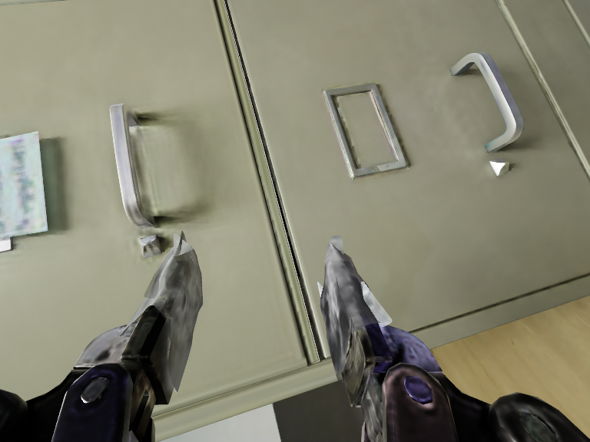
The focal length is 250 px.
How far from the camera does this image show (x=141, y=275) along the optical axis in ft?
0.56

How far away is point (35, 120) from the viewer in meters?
0.17

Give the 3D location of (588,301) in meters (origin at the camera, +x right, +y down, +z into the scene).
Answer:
(0.415, 0.117, 0.420)

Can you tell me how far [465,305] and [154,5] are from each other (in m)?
0.38

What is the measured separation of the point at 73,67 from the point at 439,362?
95.2 cm

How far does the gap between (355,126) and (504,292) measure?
188 millimetres

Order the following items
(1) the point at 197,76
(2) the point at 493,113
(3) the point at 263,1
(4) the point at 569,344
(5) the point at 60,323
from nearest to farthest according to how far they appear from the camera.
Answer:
(5) the point at 60,323
(1) the point at 197,76
(3) the point at 263,1
(2) the point at 493,113
(4) the point at 569,344

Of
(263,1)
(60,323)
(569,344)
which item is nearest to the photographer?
(60,323)

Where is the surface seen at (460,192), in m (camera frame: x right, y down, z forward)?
(0.145, -0.026, 0.248)

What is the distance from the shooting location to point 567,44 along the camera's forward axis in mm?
322

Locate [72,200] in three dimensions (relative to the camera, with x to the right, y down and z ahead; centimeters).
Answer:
(-16.7, -1.5, 16.8)

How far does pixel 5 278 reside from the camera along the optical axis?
148 mm

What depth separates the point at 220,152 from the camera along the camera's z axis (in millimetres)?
203

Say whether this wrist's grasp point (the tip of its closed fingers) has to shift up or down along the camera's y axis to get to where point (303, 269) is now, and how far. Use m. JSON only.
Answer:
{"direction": "down", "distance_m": 0.024}

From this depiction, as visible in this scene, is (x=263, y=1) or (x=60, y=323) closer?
(x=60, y=323)

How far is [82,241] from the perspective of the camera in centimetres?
16.5

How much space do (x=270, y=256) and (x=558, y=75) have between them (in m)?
0.37

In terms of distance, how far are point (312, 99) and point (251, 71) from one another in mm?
61

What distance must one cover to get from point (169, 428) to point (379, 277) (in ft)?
0.60

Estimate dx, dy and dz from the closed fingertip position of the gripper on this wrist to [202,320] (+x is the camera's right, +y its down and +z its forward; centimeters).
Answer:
(-5.3, 5.7, 7.0)

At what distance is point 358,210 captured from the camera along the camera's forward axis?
22.1 centimetres

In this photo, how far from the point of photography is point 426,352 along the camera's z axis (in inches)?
2.69

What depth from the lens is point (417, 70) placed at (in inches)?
10.67

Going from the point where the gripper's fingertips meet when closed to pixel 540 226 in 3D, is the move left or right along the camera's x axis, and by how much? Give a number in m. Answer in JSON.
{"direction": "right", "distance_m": 0.232}

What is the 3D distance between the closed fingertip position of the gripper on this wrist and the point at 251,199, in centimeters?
10.5

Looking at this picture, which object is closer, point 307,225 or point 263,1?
point 307,225

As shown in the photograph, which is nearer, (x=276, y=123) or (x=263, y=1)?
(x=276, y=123)
